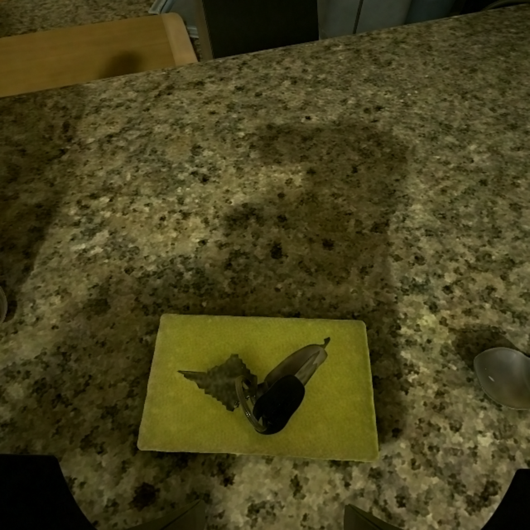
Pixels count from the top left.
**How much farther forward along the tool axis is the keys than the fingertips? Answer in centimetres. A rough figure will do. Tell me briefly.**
It's 4 centimeters.

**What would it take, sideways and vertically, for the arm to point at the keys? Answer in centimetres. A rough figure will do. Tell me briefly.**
Shift it 0 centimeters right and 3 centimeters up.

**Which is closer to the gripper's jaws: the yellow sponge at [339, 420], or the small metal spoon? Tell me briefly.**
It's the yellow sponge that's closer.

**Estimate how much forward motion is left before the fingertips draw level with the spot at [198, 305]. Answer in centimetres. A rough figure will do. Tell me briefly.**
Something like 9 centimeters.

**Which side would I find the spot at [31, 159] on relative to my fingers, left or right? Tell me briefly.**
Looks like left.

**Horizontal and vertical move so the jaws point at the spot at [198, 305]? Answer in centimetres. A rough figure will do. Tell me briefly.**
Adjust 5 centimeters left and 6 centimeters up.

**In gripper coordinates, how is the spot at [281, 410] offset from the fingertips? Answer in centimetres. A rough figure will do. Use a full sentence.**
Move the gripper 0 centimeters right, 3 centimeters up and 3 centimeters forward.

